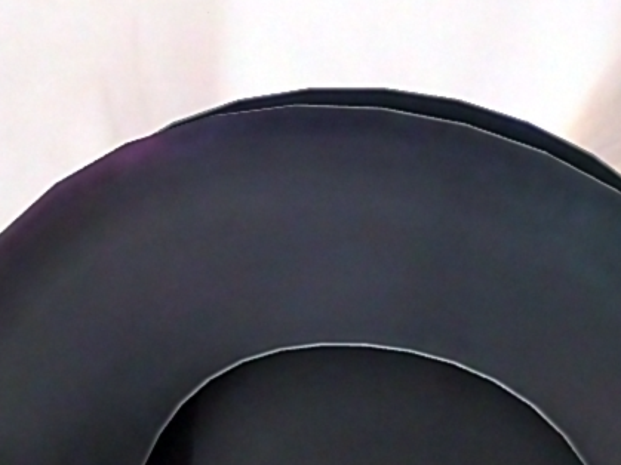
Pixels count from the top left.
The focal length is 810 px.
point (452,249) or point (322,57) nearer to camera point (452,249)
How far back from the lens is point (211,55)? 32.7 cm
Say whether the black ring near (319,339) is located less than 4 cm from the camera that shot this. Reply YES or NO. NO
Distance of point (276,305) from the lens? 7.4 cm
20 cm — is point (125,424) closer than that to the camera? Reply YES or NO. YES
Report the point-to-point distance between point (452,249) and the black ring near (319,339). 1.6 cm
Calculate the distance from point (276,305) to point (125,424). 2.0 cm
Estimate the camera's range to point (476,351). 7.2 cm
